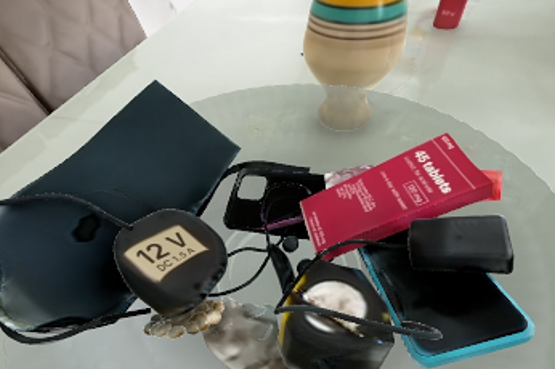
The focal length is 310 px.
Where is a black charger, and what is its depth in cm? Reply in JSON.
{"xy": [180, 260], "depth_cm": 23.7}
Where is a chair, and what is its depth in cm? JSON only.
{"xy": [58, 28], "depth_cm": 73.3}
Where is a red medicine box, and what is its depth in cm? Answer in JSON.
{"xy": [421, 178], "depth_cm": 24.5}
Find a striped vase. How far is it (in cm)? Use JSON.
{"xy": [344, 47], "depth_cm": 33.2}
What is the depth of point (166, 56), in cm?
65.4
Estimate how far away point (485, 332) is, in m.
0.177
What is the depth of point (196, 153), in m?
0.326
